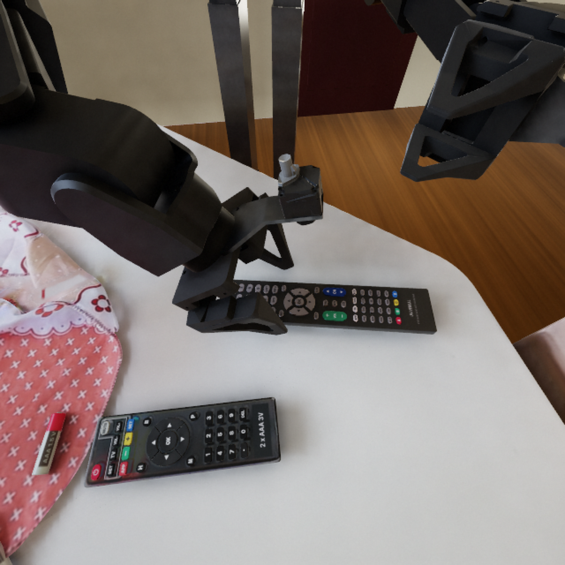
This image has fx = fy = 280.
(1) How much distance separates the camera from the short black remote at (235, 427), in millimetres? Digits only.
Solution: 222
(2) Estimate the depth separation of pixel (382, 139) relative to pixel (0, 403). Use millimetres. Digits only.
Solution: 1624
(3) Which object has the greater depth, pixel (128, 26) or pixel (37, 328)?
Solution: pixel (128, 26)
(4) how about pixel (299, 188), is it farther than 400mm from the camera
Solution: No
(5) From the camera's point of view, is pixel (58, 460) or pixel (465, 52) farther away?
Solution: pixel (58, 460)
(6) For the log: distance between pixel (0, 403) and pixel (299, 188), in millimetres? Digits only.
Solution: 319
